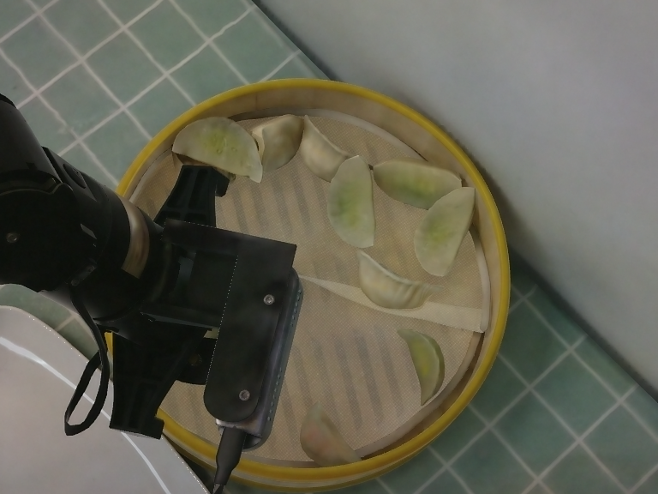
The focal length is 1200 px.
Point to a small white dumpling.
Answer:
[282,130]

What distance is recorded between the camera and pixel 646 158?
2.030 ft

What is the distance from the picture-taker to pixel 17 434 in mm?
765

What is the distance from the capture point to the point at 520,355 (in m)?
0.813

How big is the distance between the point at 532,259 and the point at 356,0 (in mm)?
216

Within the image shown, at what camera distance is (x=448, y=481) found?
0.784 m

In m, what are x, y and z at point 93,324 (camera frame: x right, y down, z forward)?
(-0.100, 0.033, 0.512)

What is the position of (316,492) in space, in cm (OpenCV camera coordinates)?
(-0.8, 15.8, 77.7)

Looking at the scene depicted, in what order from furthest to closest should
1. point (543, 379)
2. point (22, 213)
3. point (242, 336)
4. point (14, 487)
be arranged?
point (543, 379), point (14, 487), point (242, 336), point (22, 213)

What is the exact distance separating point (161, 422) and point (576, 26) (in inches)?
11.16

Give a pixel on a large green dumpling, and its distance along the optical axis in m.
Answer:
(235, 141), 0.779 m

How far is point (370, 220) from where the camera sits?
0.782m

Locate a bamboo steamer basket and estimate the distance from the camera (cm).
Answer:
[314, 480], 71.3 cm

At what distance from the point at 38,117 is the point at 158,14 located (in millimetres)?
114

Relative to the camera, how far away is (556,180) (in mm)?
715

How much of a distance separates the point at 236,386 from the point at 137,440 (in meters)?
0.249

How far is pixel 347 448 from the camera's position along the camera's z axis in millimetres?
753

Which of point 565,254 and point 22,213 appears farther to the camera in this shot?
point 565,254

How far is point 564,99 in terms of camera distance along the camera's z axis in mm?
641

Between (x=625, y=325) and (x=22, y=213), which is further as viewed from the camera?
(x=625, y=325)
